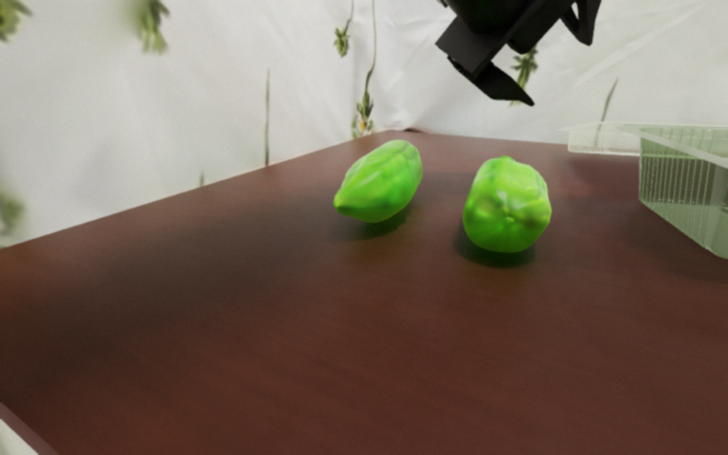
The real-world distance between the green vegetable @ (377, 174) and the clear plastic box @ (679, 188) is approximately 20 centimeters.
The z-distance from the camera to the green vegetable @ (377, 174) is 23 centimeters.
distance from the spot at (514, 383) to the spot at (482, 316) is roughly 4 centimeters
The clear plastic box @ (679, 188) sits 24 centimeters from the camera.
